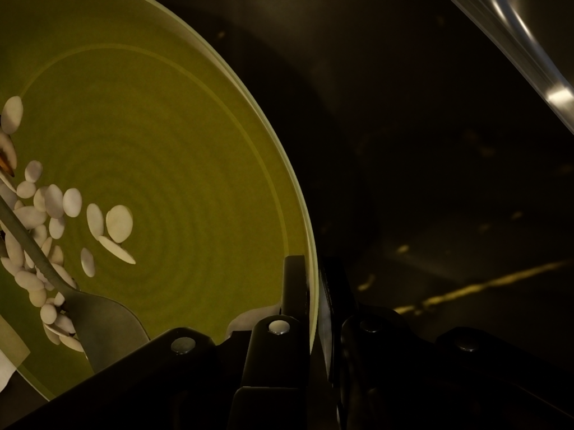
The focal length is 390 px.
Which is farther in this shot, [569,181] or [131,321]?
[131,321]

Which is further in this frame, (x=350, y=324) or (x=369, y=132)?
(x=369, y=132)

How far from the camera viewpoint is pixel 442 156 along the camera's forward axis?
11.9 centimetres

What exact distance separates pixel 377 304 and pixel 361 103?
0.233 feet

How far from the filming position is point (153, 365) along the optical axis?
7.3 centimetres

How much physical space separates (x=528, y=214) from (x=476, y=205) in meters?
0.014

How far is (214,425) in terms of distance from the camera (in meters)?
0.078

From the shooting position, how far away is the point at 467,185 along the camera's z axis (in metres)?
0.119

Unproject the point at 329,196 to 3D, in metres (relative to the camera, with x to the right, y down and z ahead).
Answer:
(0.015, -0.006, 0.138)

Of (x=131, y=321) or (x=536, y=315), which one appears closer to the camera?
(x=536, y=315)

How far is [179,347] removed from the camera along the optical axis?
0.254ft

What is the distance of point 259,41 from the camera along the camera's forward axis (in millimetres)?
130

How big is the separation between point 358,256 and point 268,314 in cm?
5.2

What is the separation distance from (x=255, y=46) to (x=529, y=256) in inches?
4.28

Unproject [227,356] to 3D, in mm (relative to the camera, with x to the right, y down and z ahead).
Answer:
(-13, 30, 84)

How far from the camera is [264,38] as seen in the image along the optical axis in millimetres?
129

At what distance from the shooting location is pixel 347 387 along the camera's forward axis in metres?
0.087

